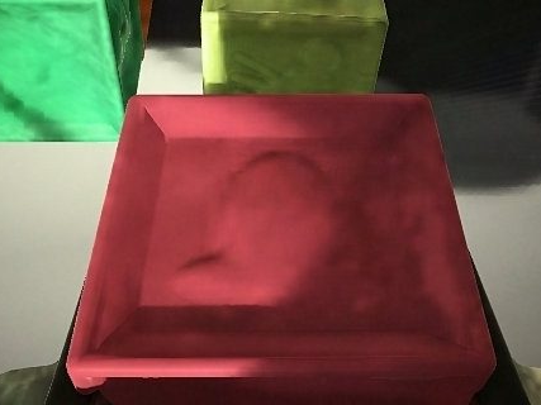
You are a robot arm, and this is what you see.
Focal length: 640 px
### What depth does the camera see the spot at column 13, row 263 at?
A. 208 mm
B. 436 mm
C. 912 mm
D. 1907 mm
B

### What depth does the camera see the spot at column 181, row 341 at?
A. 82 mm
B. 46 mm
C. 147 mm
A

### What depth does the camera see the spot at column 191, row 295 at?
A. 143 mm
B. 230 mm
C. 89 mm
C

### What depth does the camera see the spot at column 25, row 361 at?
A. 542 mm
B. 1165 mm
A

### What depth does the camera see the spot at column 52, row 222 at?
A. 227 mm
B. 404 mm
B

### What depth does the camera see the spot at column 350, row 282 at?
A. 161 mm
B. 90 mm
B

